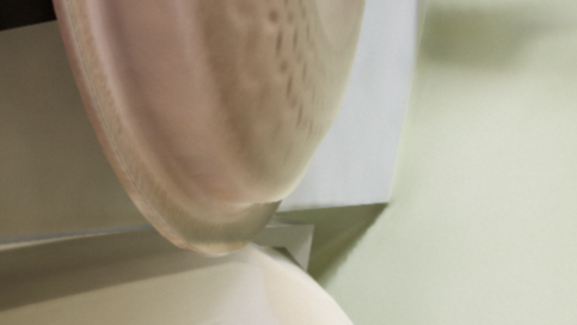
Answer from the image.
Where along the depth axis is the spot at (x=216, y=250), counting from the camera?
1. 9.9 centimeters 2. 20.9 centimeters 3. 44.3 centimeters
2.
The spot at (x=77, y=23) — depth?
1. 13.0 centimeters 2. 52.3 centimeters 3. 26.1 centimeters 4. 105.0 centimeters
1.
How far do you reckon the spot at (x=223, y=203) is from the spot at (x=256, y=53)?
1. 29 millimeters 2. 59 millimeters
2.
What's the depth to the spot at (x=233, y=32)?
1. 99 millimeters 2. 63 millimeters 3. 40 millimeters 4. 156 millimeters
4.
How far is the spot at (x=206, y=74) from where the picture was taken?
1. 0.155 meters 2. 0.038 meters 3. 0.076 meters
1.
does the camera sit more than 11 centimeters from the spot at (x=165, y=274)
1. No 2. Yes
2.
